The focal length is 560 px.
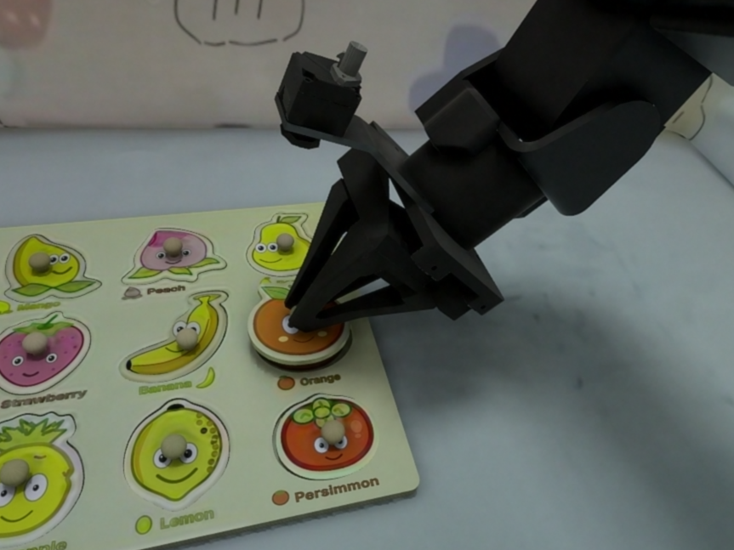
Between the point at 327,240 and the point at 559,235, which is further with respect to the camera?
the point at 559,235

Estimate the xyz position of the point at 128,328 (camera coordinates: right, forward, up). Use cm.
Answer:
(-13.7, 32.6, -3.1)

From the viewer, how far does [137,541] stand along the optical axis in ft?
0.818

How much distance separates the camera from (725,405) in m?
0.341

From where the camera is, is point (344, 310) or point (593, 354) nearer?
point (344, 310)

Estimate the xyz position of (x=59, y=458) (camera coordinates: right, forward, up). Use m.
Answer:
(-0.146, 0.270, -0.087)

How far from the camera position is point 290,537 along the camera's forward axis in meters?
0.263

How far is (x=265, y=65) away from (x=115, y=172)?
144mm

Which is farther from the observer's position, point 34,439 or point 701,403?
point 701,403

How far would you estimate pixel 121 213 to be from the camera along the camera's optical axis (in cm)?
40.2

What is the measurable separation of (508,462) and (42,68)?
1.384 feet

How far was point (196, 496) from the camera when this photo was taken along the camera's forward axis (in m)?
0.265

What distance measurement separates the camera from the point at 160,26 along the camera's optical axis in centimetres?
39.8

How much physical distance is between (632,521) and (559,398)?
7.3 centimetres

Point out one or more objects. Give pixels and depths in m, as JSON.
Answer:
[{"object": "wooden fruit puzzle board", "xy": [264, 488], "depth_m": 0.271}]

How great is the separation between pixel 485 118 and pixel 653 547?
0.731 ft

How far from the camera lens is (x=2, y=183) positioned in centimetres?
41.1

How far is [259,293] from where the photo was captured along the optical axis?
0.335 meters
